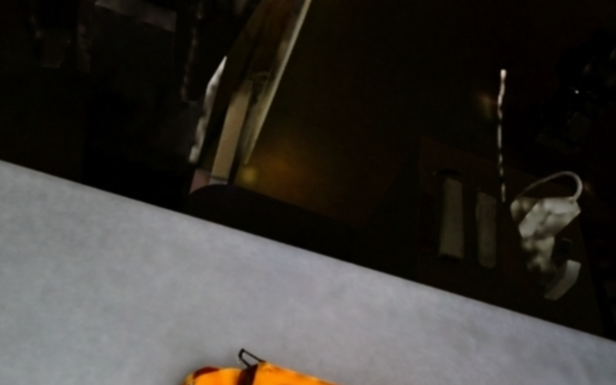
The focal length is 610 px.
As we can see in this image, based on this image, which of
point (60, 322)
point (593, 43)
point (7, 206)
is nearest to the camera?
point (60, 322)

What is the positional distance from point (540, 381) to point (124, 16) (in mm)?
555

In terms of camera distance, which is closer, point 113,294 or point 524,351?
point 113,294

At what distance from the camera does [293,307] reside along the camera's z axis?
0.49 m

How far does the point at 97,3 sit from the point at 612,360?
63.4cm

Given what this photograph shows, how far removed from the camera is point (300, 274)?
51.1cm

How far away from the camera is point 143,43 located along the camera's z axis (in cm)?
68.6

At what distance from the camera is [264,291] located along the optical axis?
1.606 feet

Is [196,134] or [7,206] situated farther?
[196,134]

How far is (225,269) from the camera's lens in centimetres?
49.1

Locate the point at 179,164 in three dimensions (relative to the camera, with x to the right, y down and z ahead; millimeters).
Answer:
(-173, -38, 819)

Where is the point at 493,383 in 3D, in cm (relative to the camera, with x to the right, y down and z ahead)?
(15.3, 15.7, 50.2)

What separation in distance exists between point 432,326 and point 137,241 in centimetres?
25.6

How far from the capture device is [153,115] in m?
0.76

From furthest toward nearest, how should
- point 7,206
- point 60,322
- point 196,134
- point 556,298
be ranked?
point 556,298 > point 196,134 > point 7,206 > point 60,322

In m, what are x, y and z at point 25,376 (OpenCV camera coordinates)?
(-0.182, 0.118, 0.392)

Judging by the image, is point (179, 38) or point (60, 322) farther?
point (60, 322)

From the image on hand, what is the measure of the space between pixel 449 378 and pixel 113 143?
53.5 centimetres

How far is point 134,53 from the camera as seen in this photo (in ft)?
2.29

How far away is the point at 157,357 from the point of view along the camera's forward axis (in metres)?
0.43

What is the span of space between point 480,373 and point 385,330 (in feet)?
0.29

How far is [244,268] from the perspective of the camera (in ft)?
1.63

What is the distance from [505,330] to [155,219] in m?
0.32
